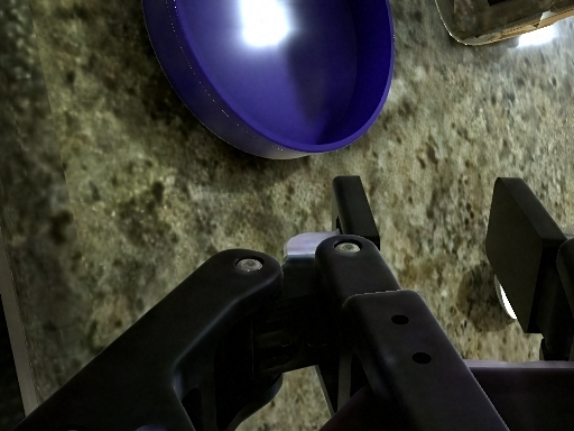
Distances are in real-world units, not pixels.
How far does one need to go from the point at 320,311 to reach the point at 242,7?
0.181 m

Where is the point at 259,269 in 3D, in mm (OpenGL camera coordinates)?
(-5, -9, -118)

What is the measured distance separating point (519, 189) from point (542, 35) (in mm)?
324

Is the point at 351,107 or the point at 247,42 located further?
the point at 351,107

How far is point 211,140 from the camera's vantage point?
257 millimetres

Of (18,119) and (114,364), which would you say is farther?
(18,119)

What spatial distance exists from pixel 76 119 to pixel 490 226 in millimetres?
134

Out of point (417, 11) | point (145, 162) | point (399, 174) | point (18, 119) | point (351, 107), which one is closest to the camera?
point (18, 119)

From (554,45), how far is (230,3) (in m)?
0.273

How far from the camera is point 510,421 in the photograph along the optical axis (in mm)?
88

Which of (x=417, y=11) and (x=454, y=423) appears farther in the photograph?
(x=417, y=11)

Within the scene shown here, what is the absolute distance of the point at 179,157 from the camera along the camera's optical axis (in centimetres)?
24.6

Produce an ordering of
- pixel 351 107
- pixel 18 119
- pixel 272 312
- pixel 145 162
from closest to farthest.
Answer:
pixel 272 312 → pixel 18 119 → pixel 145 162 → pixel 351 107

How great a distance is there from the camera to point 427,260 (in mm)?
335

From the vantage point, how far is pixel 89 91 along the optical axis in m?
0.226

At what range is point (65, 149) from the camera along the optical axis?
21.8 centimetres

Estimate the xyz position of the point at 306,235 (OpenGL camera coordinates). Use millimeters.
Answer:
(4, -4, -142)

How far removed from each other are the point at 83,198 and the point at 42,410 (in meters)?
0.142

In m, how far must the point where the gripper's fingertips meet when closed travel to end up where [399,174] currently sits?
0.159

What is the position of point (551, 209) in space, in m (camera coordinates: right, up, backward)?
(0.164, 0.004, -0.423)

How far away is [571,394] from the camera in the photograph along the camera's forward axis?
0.093m

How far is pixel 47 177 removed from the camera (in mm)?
214

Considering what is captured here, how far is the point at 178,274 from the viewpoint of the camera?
240 mm

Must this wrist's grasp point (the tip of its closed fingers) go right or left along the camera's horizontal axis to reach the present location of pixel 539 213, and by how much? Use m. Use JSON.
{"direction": "right", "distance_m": 0.020}

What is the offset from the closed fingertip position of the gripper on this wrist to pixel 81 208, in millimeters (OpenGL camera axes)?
(-100, 1, -47)

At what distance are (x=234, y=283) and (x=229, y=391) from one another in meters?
0.023

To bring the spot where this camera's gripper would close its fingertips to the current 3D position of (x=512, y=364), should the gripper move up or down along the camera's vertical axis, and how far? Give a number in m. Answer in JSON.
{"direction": "down", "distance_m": 0.023}
